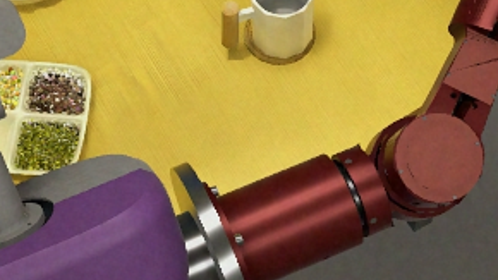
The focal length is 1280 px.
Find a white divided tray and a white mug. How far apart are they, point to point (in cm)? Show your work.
White divided tray: pixel (4, 136), depth ~ 167.3 cm
White mug: pixel (282, 23), depth ~ 163.2 cm
Difference across the image ~ 39.2 cm
Depth difference = 167.3 - 163.2 = 4.1 cm
Straight-line distance = sqrt(difference across the image**2 + depth difference**2) = sqrt(39.2**2 + 4.1**2) = 39.4 cm
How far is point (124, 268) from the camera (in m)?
1.071
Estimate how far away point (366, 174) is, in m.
1.170
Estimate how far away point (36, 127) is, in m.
1.663
